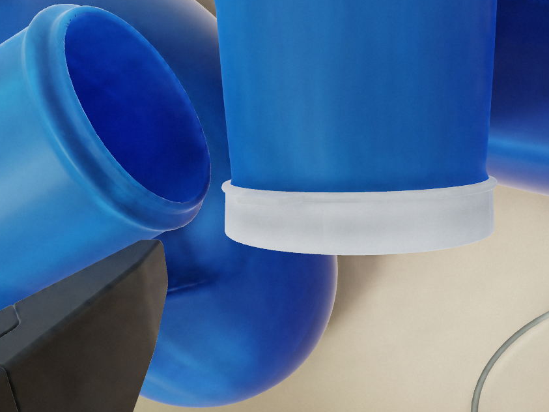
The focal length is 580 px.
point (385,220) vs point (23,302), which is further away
Point (385,220)

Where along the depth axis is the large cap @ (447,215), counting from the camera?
Around 10.7 cm

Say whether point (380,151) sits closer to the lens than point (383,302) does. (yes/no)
Yes

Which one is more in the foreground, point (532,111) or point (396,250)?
Point (396,250)

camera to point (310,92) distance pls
Around 10.4 cm

